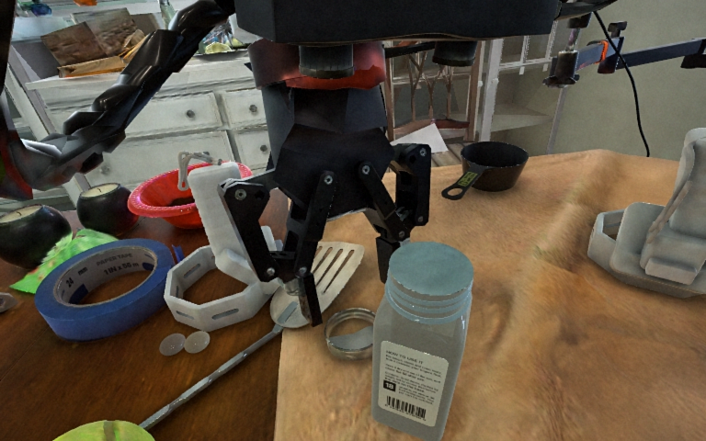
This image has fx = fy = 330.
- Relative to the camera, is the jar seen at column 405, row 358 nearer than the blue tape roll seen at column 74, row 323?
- Yep
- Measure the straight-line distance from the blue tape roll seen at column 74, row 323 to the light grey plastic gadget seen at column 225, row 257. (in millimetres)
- 132 mm
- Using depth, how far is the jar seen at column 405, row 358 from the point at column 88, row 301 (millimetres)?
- 326 mm
